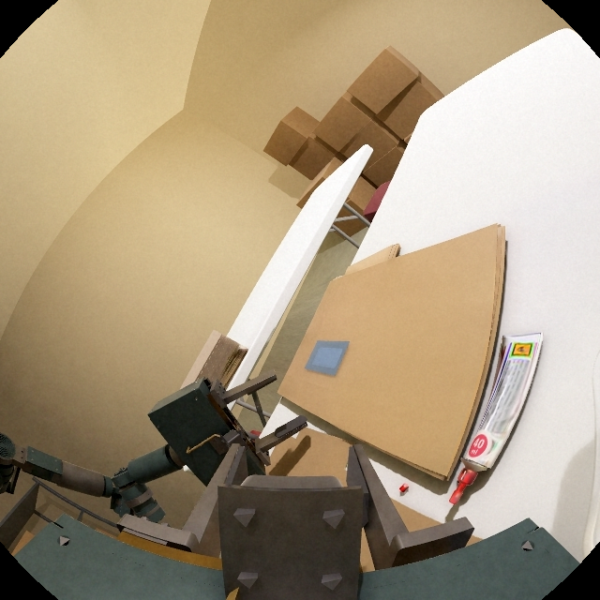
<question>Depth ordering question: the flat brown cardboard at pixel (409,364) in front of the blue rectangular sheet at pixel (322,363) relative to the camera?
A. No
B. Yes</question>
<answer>B. Yes</answer>
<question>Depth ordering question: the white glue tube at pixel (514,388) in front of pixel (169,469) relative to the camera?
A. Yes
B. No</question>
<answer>A. Yes</answer>
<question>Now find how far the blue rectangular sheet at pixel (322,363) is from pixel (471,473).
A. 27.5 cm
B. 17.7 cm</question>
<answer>A. 27.5 cm</answer>
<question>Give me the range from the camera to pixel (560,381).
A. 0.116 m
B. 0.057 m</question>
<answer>A. 0.116 m</answer>
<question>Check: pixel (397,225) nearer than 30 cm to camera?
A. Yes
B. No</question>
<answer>B. No</answer>
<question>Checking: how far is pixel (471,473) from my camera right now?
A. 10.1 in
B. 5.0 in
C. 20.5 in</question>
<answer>B. 5.0 in</answer>
